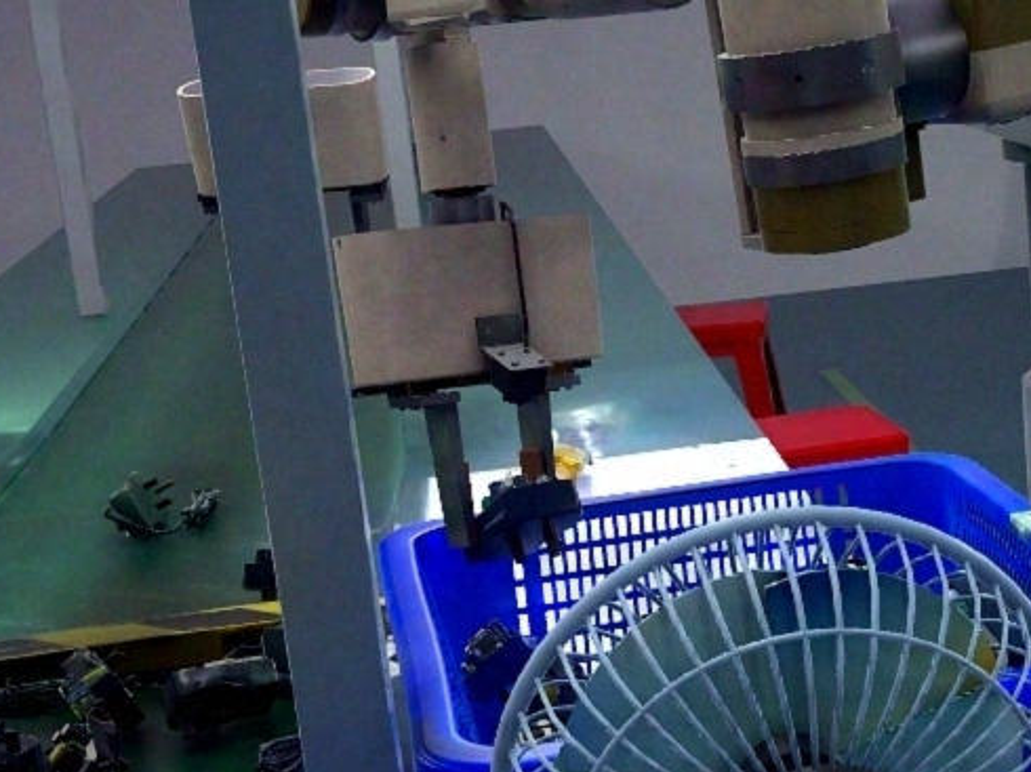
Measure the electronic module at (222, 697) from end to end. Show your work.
Real span ≈ 7.9 cm
Endpoints: (162, 713), (279, 683)
Span in pixels = √((279 − 162)² + (713 − 683)²) = 121 px
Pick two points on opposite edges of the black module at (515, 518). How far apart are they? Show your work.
Real span ≈ 5.9 cm
Endpoints: (476, 518), (582, 518)
Span in pixels = 582 − 476 = 106 px
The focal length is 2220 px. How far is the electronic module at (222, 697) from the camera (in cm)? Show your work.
Distance = focal length × real span / span in pixels = 2220 × 7.9 / 121 = 144.9 cm
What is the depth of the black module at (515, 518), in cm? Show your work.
Distance = focal length × real span / span in pixels = 2220 × 5.9 / 106 = 123.6 cm
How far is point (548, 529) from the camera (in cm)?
121.7
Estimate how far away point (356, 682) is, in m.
1.078
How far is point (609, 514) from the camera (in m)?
1.430
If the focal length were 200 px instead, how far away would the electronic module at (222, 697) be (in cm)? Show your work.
Distance = focal length × real span / span in pixels = 200 × 7.9 / 121 = 13.1 cm
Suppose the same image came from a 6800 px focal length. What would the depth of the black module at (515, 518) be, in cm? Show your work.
Distance = focal length × real span / span in pixels = 6800 × 5.9 / 106 = 378.5 cm
